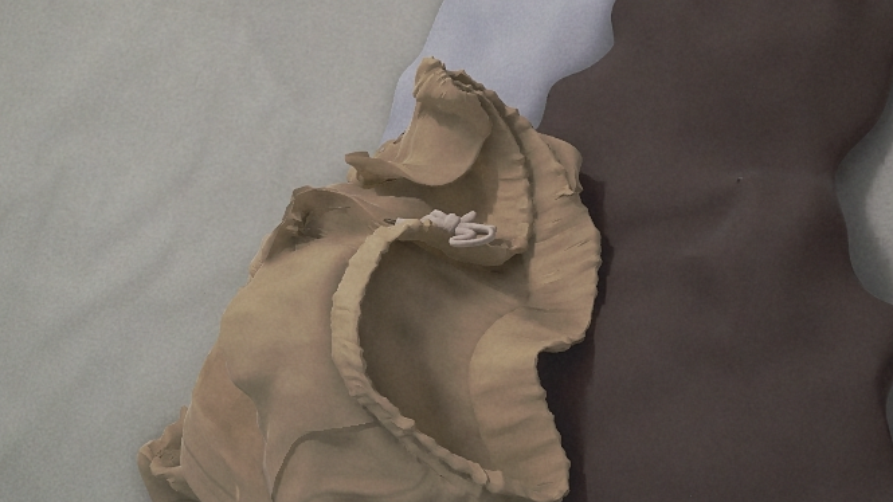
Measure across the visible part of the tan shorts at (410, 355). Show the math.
True size ~ 18.5 cm
Edge pixels: (251, 262), (561, 444)
Size in pixels = sqrt((561 - 251)**2 + (444 - 262)**2) = 359 px
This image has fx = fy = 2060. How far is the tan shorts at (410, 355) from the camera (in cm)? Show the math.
Depth = focal length * true size / size in pixels = 2060 * 18.5 / 359 = 106.2 cm
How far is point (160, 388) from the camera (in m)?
1.220
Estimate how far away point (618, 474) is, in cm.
102.7
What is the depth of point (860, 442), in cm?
99.4
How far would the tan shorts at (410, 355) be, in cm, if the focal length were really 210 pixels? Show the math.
Depth = focal length * true size / size in pixels = 210 * 18.5 / 359 = 10.8 cm
